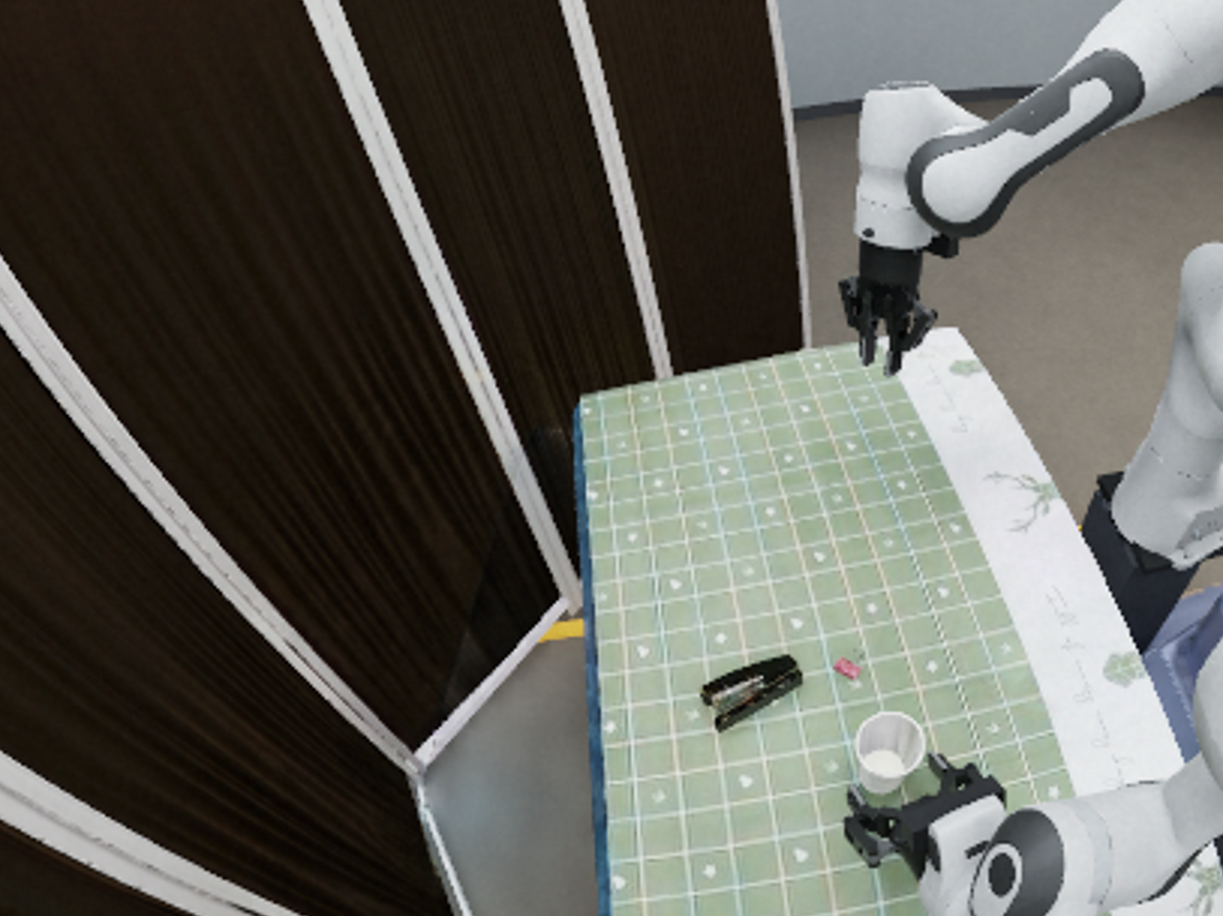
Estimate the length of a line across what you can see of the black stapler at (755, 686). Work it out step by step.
Actual size ≈ 11.3 cm
Edge pixels: (712, 708), (798, 665)
Size in the image = sqrt((798 - 712)^2 + (708 - 665)^2) = 96 px
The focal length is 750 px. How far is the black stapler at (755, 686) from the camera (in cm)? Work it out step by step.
Depth = focal length * actual size / size in the image = 750 * 11.3 / 96 = 88.3 cm
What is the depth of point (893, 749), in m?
0.750
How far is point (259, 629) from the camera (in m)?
1.189
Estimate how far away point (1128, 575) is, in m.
0.821
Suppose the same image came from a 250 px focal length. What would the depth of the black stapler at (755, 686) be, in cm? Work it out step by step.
Depth = focal length * actual size / size in the image = 250 * 11.3 / 96 = 29.4 cm
